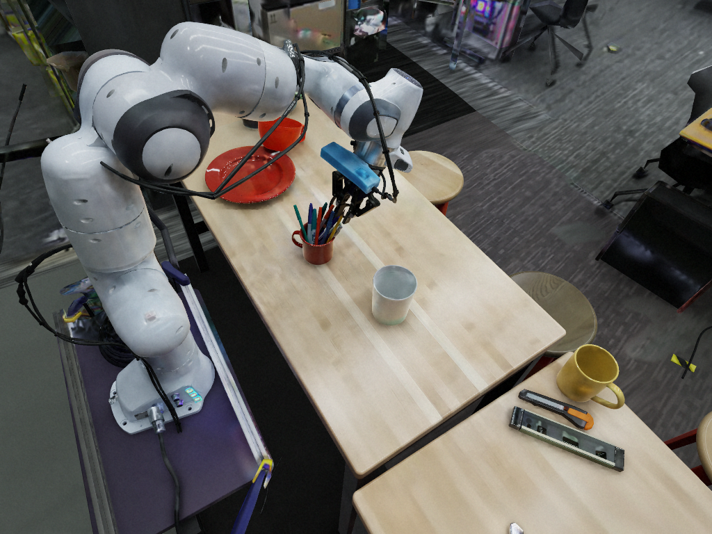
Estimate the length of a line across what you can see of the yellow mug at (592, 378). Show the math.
True size ≈ 11.5 cm
Opposite edges: (588, 400), (599, 347)
Apparent size = √((599 − 588)² + (400 − 347)²) = 54 px
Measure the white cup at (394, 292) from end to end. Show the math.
True size ≈ 14.2 cm
Opposite edges: (393, 325), (395, 265)
Apparent size = √((395 − 393)² + (325 − 265)²) = 60 px
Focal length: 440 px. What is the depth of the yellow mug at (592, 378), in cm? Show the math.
Depth = focal length × true size ÷ apparent size = 440 × 11.5 ÷ 54 = 93.7 cm
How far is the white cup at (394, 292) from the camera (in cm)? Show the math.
Depth = focal length × true size ÷ apparent size = 440 × 14.2 ÷ 60 = 104.1 cm
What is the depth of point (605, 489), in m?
0.830
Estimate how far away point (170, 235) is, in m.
2.485
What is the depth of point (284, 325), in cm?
102.1
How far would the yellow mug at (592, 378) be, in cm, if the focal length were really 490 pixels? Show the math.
Depth = focal length × true size ÷ apparent size = 490 × 11.5 ÷ 54 = 104.4 cm
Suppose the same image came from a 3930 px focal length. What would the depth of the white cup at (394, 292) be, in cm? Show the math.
Depth = focal length × true size ÷ apparent size = 3930 × 14.2 ÷ 60 = 930.1 cm
